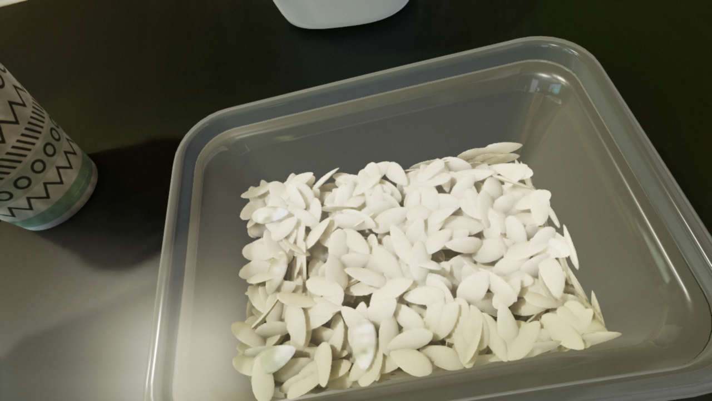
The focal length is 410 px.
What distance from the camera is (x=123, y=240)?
0.25m

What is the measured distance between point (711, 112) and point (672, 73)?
0.03 meters

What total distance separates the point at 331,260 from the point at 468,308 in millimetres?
60

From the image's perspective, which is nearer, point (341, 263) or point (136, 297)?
point (341, 263)

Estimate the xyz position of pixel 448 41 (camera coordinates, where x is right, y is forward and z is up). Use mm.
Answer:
(64, 284, 109)

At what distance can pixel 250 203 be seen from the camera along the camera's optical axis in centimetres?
20.7

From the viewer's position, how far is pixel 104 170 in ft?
0.93

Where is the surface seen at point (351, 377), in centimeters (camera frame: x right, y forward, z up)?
(-0.2, 15.8, -6.8)

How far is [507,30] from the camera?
10.97 inches

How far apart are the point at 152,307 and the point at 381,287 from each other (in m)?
0.13

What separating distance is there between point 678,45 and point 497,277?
0.647 feet

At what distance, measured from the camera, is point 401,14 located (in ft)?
1.01

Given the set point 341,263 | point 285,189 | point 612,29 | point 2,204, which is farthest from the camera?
point 612,29

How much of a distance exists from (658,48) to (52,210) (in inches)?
14.99

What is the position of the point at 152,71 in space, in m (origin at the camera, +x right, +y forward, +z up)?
(-0.163, 0.330, 0.103)

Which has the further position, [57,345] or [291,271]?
[57,345]

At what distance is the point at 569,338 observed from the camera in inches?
6.07

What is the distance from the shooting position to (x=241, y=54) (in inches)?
12.59

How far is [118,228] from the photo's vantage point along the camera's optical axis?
255 mm

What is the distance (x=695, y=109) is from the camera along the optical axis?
222mm

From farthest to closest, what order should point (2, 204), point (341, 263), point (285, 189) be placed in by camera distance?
1. point (2, 204)
2. point (285, 189)
3. point (341, 263)

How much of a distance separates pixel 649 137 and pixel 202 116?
0.905 feet
